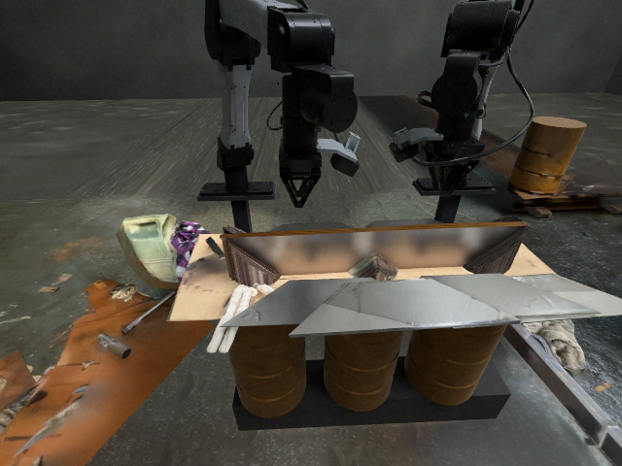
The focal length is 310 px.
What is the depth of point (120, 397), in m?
0.884
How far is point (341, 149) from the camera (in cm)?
49.9
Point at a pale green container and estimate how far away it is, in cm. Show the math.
Pixel: (139, 231)
Endpoints: (145, 215), (150, 286)
Span in pixels = sqrt((150 - 145)**2 + (286 - 215)**2) = 71 px
Physical span ~ 26.9 cm
Distance = focal length * physical span / span in pixels = 310 * 26.9 / 71 = 117.5 cm
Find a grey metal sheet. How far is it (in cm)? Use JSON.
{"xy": [529, 298], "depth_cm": 46.7}
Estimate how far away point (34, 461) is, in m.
0.752
